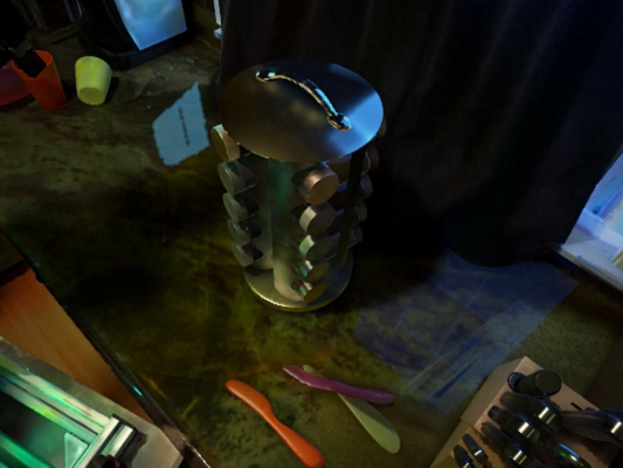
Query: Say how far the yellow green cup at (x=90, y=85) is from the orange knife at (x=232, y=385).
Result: Approximately 721 millimeters
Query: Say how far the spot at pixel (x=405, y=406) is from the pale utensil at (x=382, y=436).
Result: Approximately 56 millimeters
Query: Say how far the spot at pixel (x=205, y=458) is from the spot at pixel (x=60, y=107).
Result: Approximately 821 millimeters
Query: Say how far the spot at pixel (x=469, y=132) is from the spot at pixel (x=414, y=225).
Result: Approximately 193 millimeters
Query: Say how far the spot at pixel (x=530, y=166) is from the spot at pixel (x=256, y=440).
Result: Approximately 550 millimeters
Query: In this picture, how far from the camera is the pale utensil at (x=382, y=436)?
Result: Approximately 604 millimeters
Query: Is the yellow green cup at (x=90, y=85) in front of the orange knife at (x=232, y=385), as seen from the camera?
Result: No
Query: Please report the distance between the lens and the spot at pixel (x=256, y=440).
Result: Approximately 601 millimeters
